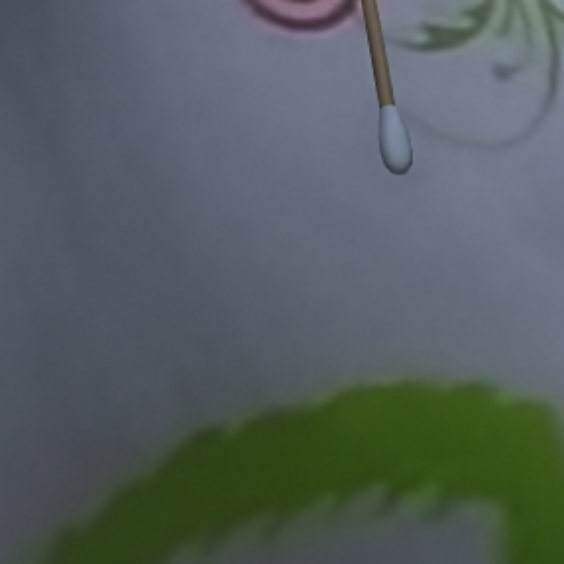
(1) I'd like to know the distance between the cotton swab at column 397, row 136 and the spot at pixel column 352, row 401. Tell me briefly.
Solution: Just about 3.4 centimeters.
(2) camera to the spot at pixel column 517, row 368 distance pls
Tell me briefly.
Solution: Looks like 10.0 centimeters.
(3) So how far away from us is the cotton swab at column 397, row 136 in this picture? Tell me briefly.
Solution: Around 10.6 centimeters.
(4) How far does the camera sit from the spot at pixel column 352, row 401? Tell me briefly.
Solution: The depth is 9.5 centimeters.
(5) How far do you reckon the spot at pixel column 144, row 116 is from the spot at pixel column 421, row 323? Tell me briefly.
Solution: 4.2 centimeters
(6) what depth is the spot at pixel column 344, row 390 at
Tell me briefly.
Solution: About 9.6 centimeters.
